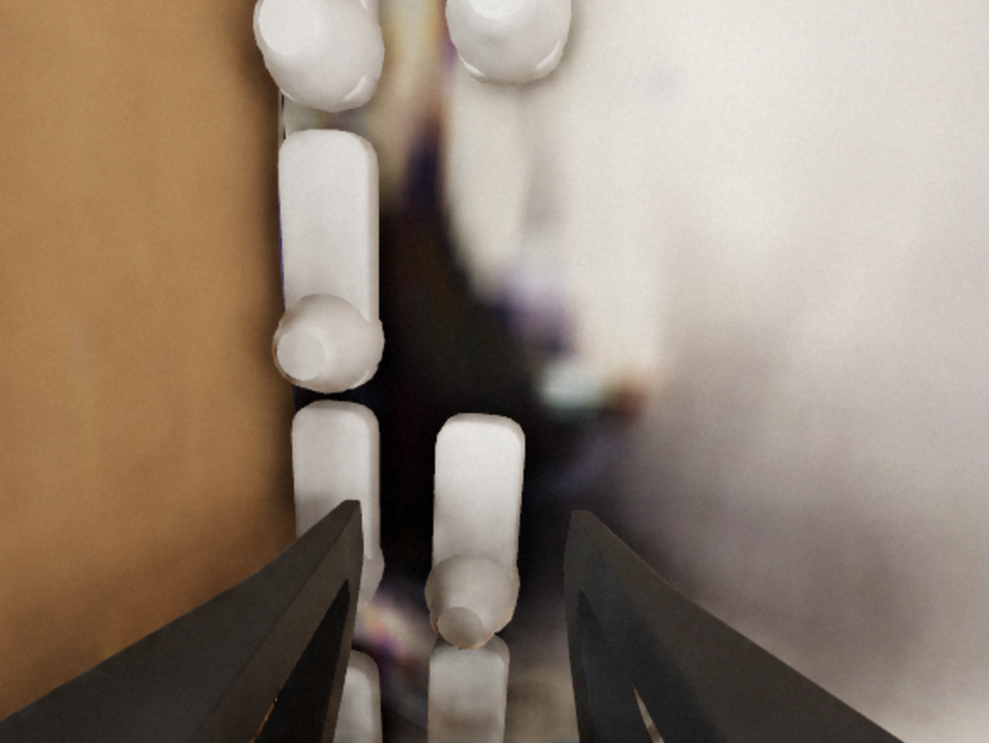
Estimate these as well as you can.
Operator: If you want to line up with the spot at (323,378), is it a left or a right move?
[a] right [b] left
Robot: [b] left
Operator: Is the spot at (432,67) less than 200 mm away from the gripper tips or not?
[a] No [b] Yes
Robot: [b] Yes
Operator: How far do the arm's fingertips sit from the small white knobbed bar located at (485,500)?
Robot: 7 mm
